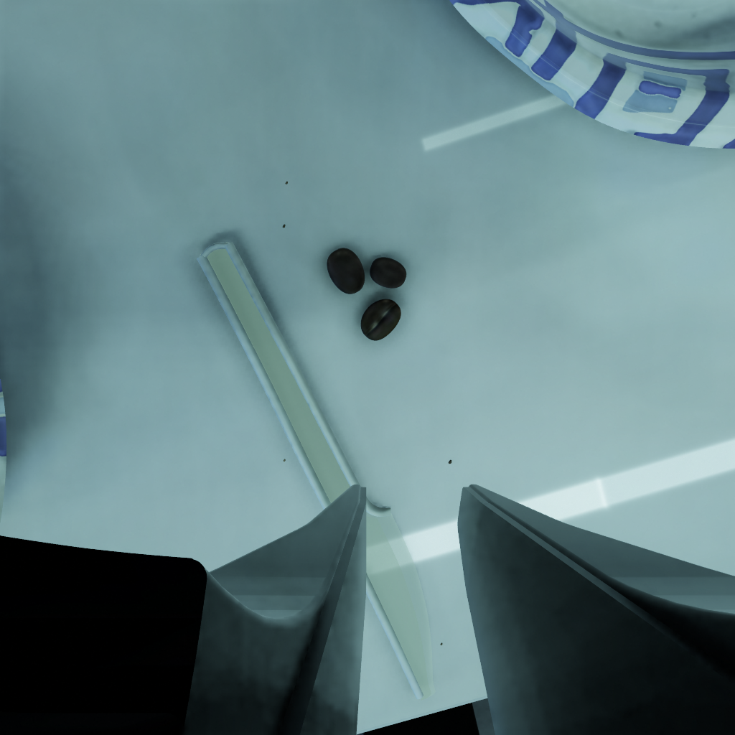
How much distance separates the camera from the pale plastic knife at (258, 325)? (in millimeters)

~165 mm

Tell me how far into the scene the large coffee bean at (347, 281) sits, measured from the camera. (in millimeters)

~161 mm

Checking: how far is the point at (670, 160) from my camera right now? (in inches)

~6.3 in

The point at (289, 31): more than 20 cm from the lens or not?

nope

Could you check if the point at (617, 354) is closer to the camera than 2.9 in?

nope

